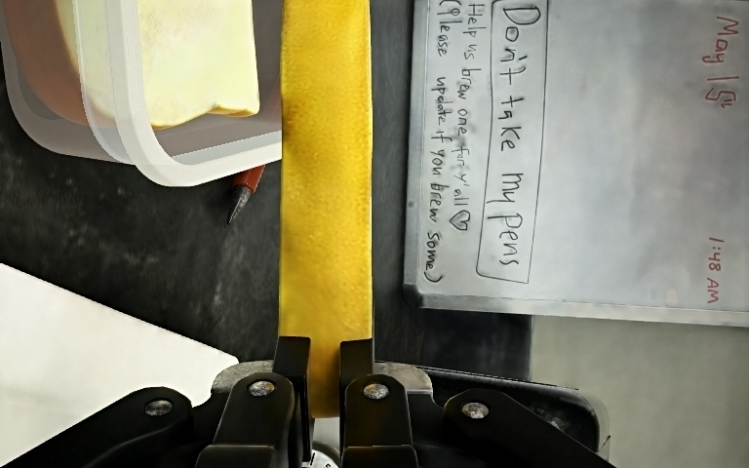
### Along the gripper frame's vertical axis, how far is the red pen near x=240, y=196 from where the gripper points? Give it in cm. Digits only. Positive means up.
-4.1

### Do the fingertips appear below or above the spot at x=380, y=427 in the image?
above

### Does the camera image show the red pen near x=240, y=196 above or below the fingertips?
above

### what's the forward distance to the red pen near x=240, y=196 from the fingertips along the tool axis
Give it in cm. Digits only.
20.3

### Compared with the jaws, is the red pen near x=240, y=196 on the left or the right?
left

